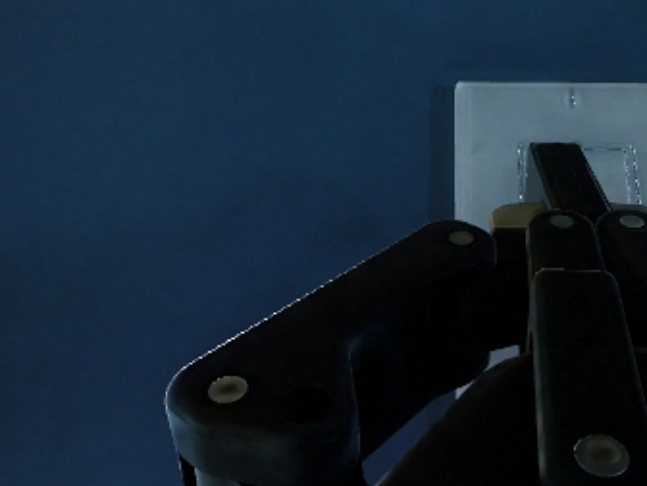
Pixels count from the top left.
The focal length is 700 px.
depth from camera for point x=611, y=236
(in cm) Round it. Roughly 11 cm.
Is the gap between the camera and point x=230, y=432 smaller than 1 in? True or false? False.
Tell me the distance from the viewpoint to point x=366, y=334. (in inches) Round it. Roughly 4 in.
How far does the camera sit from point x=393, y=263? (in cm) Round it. Roughly 11 cm.
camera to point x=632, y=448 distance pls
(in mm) Roughly 70 mm.
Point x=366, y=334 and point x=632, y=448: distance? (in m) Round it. Roughly 0.04 m.
